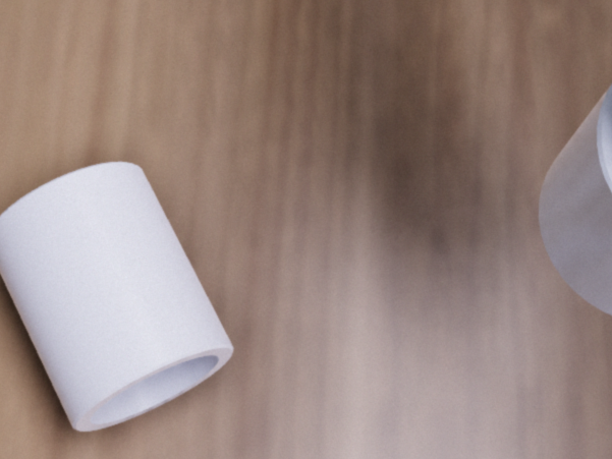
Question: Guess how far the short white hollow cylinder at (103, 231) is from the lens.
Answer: The distance from the camera to the short white hollow cylinder at (103, 231) is 25.0 cm.

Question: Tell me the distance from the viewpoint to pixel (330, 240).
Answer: From the viewpoint of this photo, pixel (330, 240) is 29.0 cm away.

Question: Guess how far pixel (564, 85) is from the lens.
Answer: From where the picture was taken, pixel (564, 85) is about 30.9 cm away.

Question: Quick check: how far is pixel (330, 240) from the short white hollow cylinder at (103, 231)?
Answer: Between pixel (330, 240) and the short white hollow cylinder at (103, 231), the distance is 5.9 cm.

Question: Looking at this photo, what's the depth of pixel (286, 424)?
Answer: Pixel (286, 424) sits 27.6 cm from the camera.

